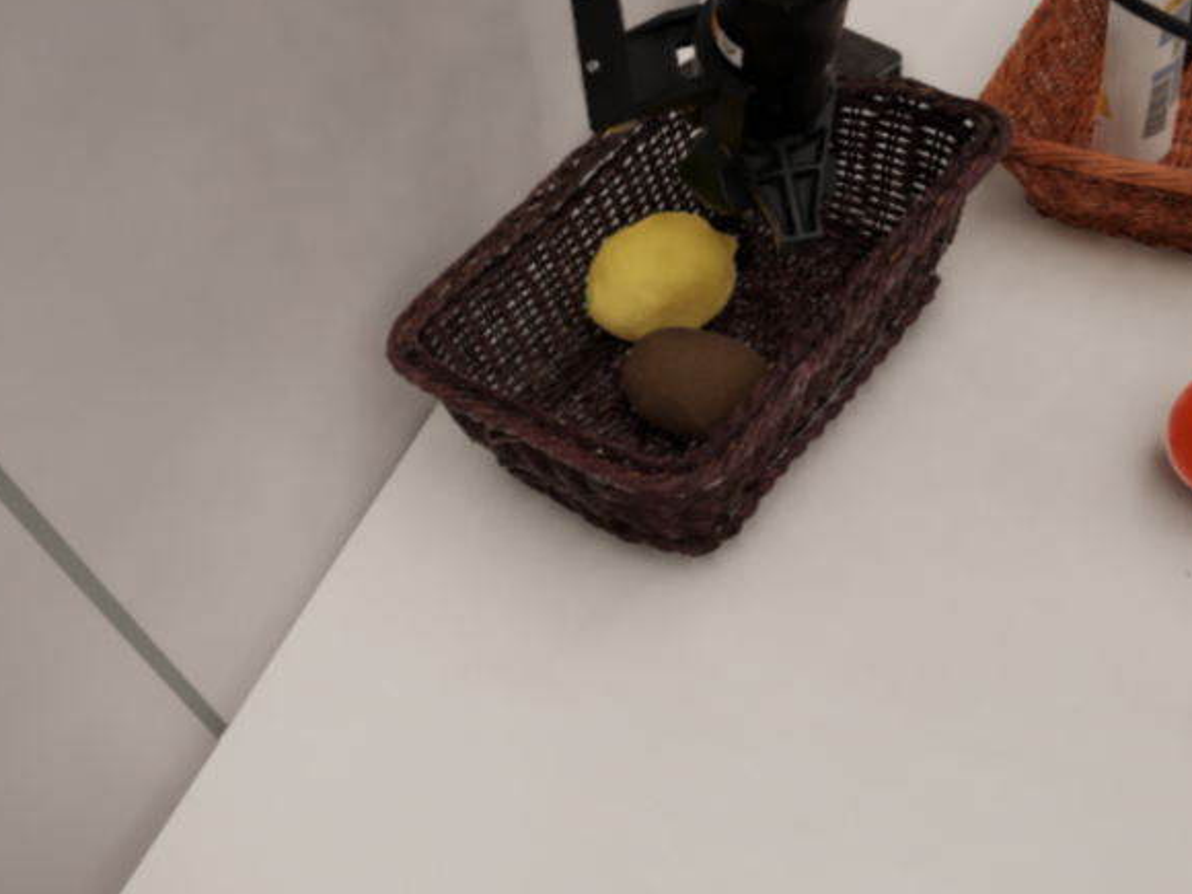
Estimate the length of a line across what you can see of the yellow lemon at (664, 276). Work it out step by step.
True size ~ 8.1 cm
Edges: (587, 276), (735, 276)
Apparent size = 735 - 587 = 148 px
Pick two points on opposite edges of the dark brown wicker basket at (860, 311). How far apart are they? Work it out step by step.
True size ~ 20.3 cm
Edges: (581, 144), (862, 384)
Apparent size = sqrt((862 - 581)**2 + (384 - 144)**2) = 370 px
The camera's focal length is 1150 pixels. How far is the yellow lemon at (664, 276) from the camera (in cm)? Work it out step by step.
Distance = focal length * true size / apparent size = 1150 * 8.1 / 148 = 62.9 cm
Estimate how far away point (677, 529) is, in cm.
53.8
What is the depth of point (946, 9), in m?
0.835
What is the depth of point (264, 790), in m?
0.528
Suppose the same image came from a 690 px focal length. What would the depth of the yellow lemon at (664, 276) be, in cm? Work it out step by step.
Distance = focal length * true size / apparent size = 690 * 8.1 / 148 = 37.8 cm
